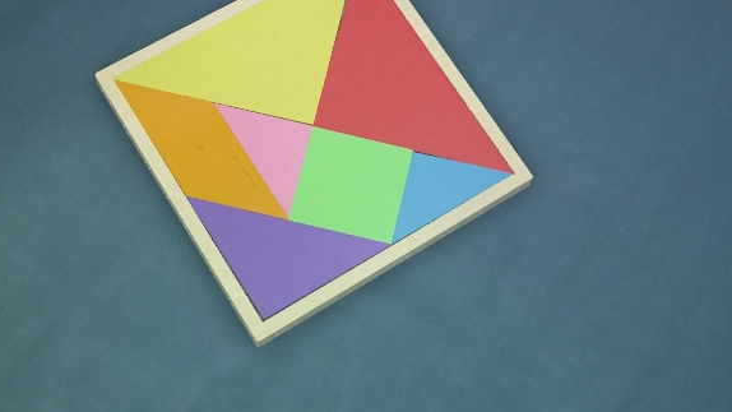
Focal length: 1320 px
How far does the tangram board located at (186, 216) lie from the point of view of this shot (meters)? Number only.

0.525

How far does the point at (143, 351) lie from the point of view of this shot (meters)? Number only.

0.511

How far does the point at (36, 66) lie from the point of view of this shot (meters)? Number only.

0.552

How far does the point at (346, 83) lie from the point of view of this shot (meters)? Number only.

0.552

